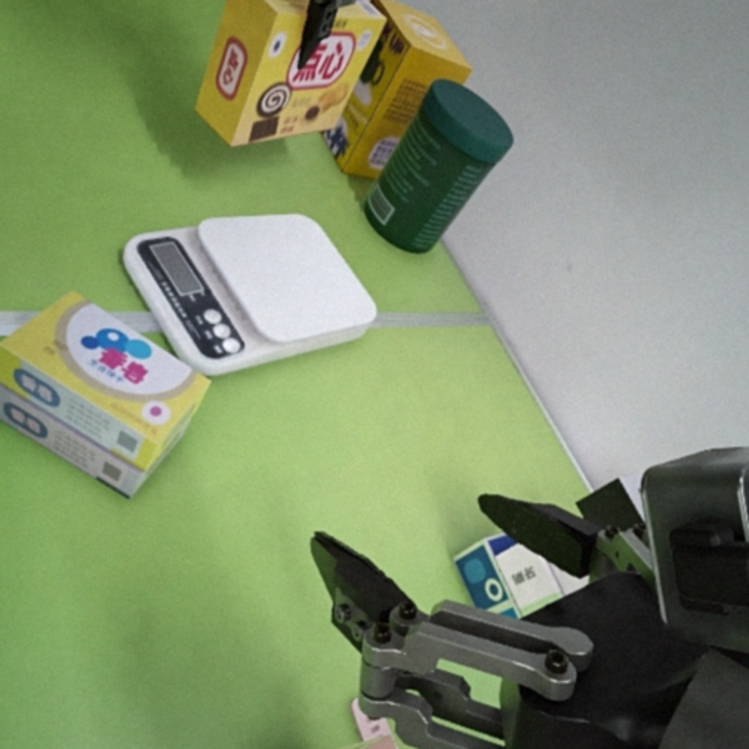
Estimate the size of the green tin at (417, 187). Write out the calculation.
True size ≈ 13.1 cm
Edges: (381, 236), (451, 143)
Size in pixels = √((451 − 381)² + (236 − 143)²) = 116 px
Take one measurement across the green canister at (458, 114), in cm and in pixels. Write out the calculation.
True size ≈ 10.1 cm
Edges: (426, 90), (507, 150)
Size in pixels = √((507 − 426)² + (150 − 90)²) = 101 px
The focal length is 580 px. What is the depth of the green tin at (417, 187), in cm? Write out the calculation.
Distance from the camera = focal length × true size / size in pixels = 580 × 13.1 / 116 = 65.5 cm
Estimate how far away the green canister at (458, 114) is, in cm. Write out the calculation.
Distance from the camera = focal length × true size / size in pixels = 580 × 10.1 / 101 = 58.0 cm
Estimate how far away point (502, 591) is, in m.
0.426
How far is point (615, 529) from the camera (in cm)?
22.8
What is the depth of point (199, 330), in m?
0.440
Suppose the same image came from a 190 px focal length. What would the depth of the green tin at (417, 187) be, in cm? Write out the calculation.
Distance from the camera = focal length × true size / size in pixels = 190 × 13.1 / 116 = 21.5 cm
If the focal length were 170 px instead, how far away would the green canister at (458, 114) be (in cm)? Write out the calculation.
Distance from the camera = focal length × true size / size in pixels = 170 × 10.1 / 101 = 17.0 cm
